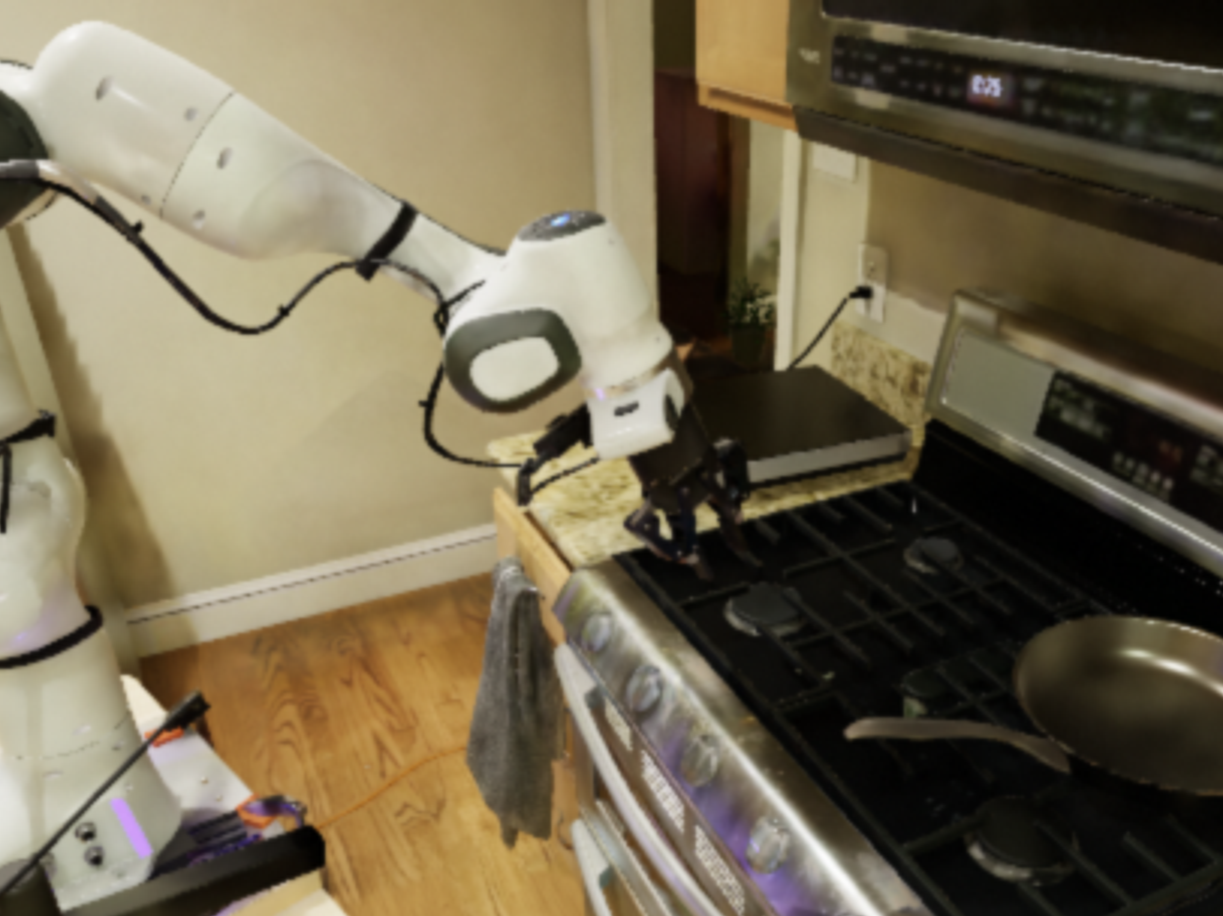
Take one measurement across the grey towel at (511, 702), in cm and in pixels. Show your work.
True size ≈ 14.4 cm
Endpoints: (475, 697), (566, 710)
Size in pixels = √((566 − 475)² + (710 − 697)²) = 92 px
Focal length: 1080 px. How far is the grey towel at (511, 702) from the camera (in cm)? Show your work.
Depth = focal length × true size / size in pixels = 1080 × 14.4 / 92 = 169.0 cm
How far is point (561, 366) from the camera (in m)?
0.858
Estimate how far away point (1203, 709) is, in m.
1.076
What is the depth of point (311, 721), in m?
2.573
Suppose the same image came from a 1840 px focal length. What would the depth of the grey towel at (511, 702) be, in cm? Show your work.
Depth = focal length × true size / size in pixels = 1840 × 14.4 / 92 = 288.0 cm
